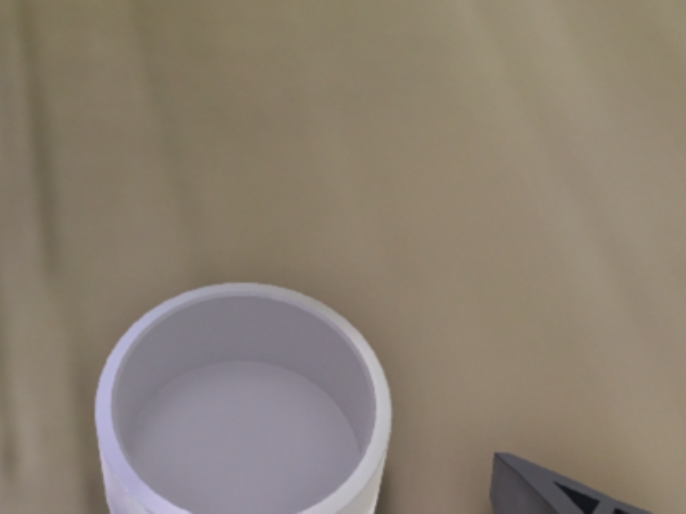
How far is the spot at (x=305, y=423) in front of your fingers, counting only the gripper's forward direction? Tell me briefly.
10 millimeters forward.
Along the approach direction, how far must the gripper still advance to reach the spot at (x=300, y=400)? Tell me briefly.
It's 12 millimeters.
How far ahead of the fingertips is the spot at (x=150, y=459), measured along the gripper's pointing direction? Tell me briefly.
The spot at (x=150, y=459) is 6 millimeters ahead.
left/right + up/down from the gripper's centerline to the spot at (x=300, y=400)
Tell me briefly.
Shift 7 millimeters to the right and 1 millimeter up.
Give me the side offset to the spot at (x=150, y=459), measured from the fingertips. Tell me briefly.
It's 8 millimeters to the left.
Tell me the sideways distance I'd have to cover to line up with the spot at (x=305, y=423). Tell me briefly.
I'd say 7 millimeters to the right.
